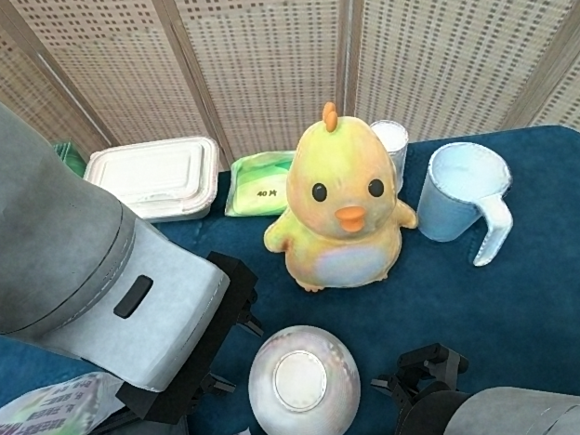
Operator: Is it the white measuring cup located at x=469, y=177 or the yellow toy chick located at x=354, y=191 that's closer to the camera?
Robot: The yellow toy chick is closer to the camera.
Operator: How much distance separates the camera from point x=372, y=203?
Robot: It's about 24.8 cm away.
Operator: Which object has the greater depth, point x=408, y=391 or point x=61, y=386?
Robot: The more distant is point x=61, y=386.
Operator: Need depth of point x=104, y=269 from the camera.
Robot: Roughly 15.4 cm from the viewpoint.
